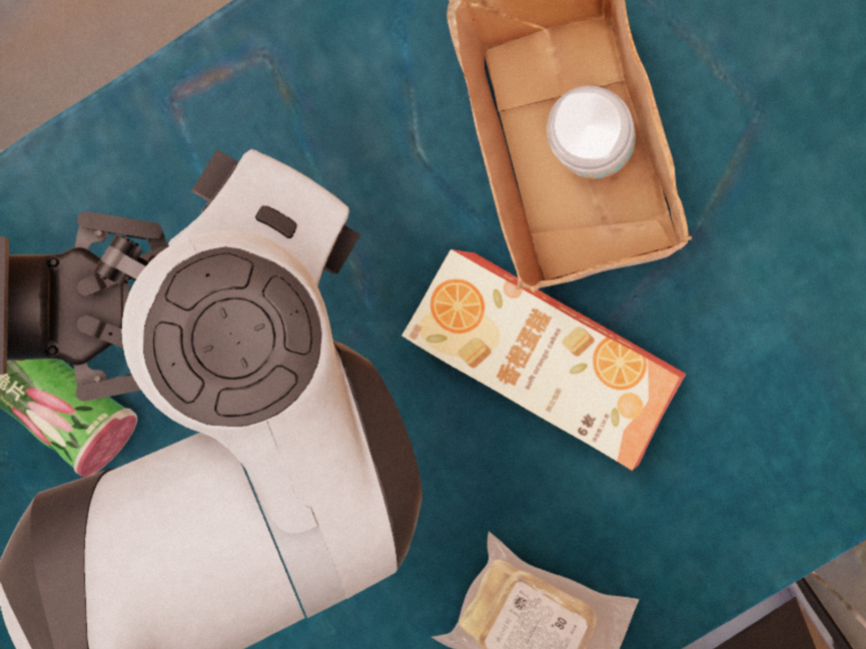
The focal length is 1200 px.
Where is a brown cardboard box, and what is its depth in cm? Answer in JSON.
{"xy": [542, 27], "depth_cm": 105.1}
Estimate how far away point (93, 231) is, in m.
0.87
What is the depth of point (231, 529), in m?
0.50
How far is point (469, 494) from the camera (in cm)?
104.4
